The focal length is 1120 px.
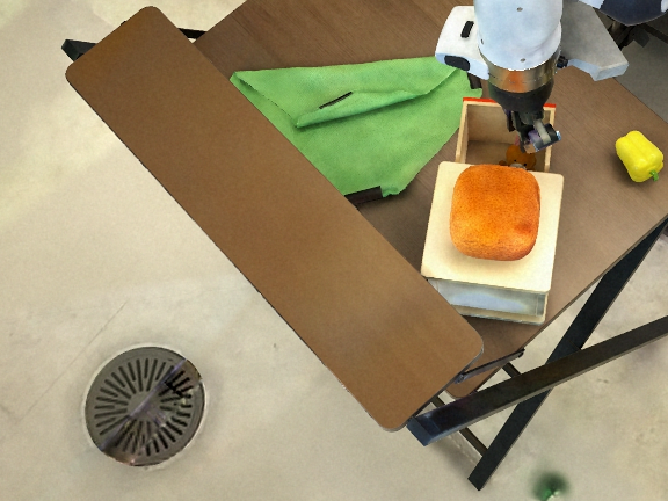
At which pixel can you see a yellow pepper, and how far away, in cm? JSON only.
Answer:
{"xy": [650, 157], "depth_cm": 136.6}

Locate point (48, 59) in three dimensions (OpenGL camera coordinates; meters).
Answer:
(-0.617, 0.412, -2.442)

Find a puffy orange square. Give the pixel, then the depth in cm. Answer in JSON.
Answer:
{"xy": [483, 197], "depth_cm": 123.1}

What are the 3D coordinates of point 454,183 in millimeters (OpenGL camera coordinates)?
(141, 79, -1316)

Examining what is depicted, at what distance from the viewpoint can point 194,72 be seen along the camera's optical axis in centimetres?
139.9

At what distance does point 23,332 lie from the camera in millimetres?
2216

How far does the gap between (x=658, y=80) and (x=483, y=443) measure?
822 mm

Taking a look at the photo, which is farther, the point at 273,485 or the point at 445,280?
the point at 273,485

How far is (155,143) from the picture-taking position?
1.37 metres

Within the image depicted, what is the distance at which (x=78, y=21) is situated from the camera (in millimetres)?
2469

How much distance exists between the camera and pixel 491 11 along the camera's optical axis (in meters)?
1.06

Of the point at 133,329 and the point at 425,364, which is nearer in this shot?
the point at 425,364

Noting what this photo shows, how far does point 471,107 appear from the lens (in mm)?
1378

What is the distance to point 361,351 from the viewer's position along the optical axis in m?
1.24

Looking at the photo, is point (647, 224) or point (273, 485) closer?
point (647, 224)

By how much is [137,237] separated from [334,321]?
1.09 metres

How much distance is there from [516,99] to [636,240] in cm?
28.5

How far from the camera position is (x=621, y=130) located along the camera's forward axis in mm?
1433

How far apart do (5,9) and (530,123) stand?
161.9 cm
